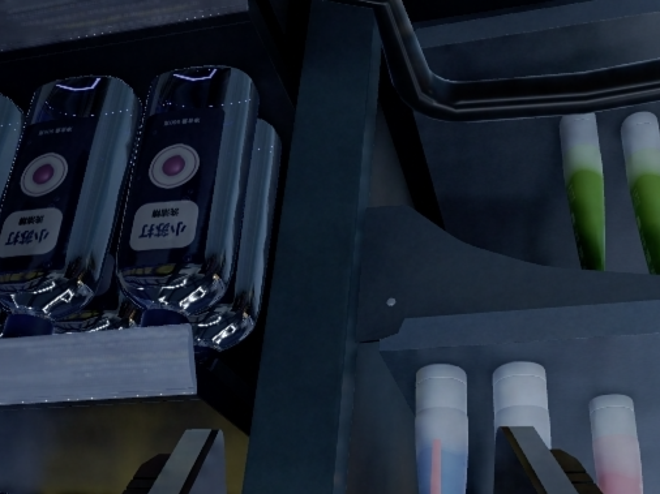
**Is the toothpaste near (449, 395) at a distance of less than 10 centimetres from the tips of the gripper fingers? Yes or no?**
No

**how far ahead of the gripper tips is the point at (75, 364) along its axis
Answer in centimeters.**
33.0 centimetres

**How far should I advance the hand so its fingertips are level with the point at (525, 339), in centimeters?**
29.4 centimetres

**how far do I still have to push forward to be even with the point at (338, 250)
Answer in centimeters.**
34.5 centimetres

**lateral offset of the point at (75, 364) from the gripper fingers, in centimeters?**
Left 18.0 centimetres

